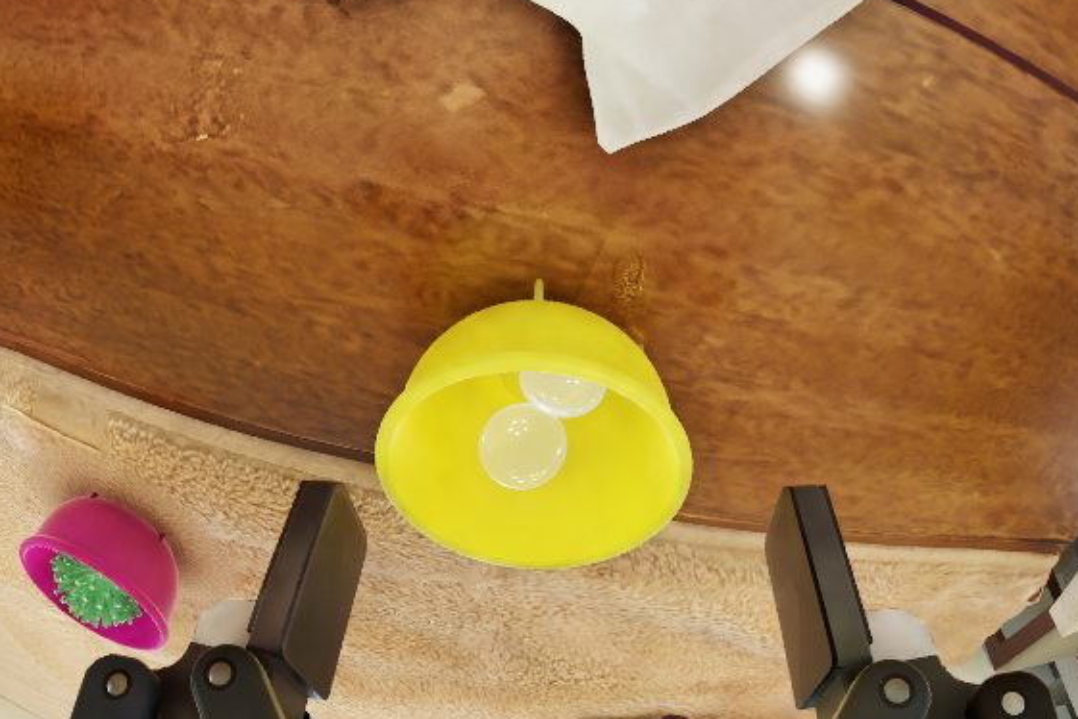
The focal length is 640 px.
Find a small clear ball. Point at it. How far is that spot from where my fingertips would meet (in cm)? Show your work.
Where the fingertips would meet: pixel (564, 476), depth ≈ 12.4 cm
Small clear ball: pixel (512, 437), depth ≈ 14.0 cm
Ahead = object depth − fingertip depth = 14.0 − 12.4 = 1.6 cm
Right of the fingertips ≈ -1.3 cm
Down from the fingertips ≈ -0.4 cm
Straight-line distance = √(ahead² + right² + down²) = √(1.6² + (-1.3)² + (-0.4)²) = 2.1 cm
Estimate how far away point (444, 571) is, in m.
0.173
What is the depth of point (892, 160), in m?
0.119
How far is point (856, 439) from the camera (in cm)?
16.2
